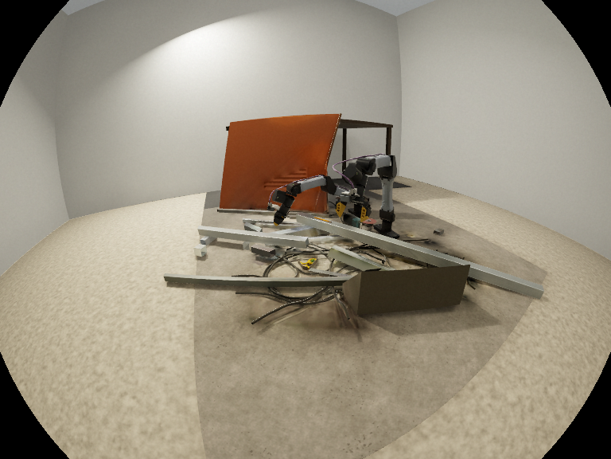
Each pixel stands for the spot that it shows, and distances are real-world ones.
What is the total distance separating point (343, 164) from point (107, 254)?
9.267 feet

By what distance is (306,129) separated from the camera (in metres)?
1.56

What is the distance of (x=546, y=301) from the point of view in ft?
1.88

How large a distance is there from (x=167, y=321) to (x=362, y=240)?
94.0 centimetres

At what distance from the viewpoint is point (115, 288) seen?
0.77 meters

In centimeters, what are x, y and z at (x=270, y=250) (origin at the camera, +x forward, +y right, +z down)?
(101.9, -15.7, 9.6)

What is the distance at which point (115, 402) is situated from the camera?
318mm

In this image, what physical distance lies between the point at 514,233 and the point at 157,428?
7.457ft

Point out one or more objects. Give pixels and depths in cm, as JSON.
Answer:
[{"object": "short silver tube", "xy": [356, 260], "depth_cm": 93.7}, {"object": "long grey tube", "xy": [309, 280], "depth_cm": 83.8}, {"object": "long silver square metal tube", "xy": [439, 260], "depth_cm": 89.4}]

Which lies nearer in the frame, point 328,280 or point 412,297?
point 412,297

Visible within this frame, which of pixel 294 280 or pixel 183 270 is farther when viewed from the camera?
pixel 183 270

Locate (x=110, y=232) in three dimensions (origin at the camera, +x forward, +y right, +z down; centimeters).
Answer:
(139.7, -161.7, 2.3)

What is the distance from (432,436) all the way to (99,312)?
117.2cm

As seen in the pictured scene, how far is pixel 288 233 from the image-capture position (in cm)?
122.2

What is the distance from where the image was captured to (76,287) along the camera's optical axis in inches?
28.28

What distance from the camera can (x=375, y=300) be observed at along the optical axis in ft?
2.24

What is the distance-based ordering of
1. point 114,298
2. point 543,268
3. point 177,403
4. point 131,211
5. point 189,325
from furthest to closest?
point 131,211 > point 543,268 > point 114,298 > point 189,325 > point 177,403

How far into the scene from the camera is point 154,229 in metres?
1.43
